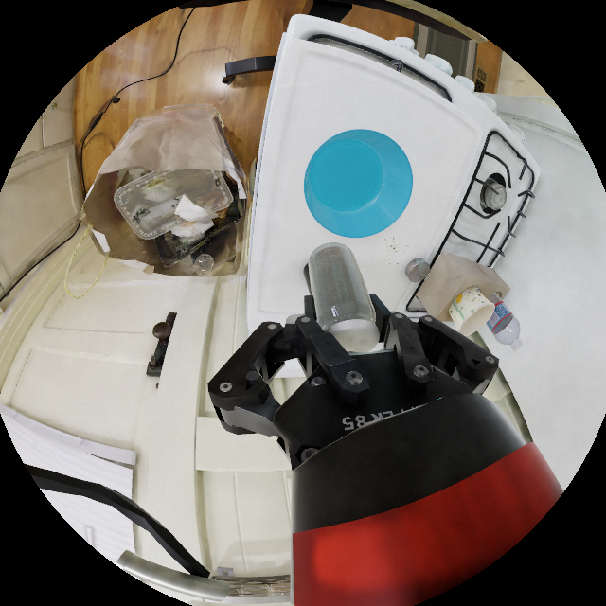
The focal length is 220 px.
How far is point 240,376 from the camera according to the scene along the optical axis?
8.2cm

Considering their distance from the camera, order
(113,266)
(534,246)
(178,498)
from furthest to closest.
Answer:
1. (113,266)
2. (534,246)
3. (178,498)

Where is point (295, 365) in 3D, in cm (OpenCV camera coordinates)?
(-1.3, 11.8, 40.5)

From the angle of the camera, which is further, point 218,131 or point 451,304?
point 218,131

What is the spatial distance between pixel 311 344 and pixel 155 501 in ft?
1.295

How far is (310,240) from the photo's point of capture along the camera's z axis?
0.288 metres

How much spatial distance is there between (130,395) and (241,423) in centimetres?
59.6

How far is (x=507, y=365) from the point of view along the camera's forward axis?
1.362 ft

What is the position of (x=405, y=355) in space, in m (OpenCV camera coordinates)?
(0.044, 0.023, 0.087)

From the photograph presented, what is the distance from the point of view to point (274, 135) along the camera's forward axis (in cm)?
18.7

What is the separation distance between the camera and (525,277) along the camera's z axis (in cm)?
36.7

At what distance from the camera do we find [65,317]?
0.529 metres

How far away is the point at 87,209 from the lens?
0.230 m

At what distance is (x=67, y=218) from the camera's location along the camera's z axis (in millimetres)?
674

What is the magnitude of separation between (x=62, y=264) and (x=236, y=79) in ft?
4.168

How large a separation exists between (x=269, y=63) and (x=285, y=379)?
114.8 cm

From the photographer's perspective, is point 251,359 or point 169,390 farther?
point 169,390
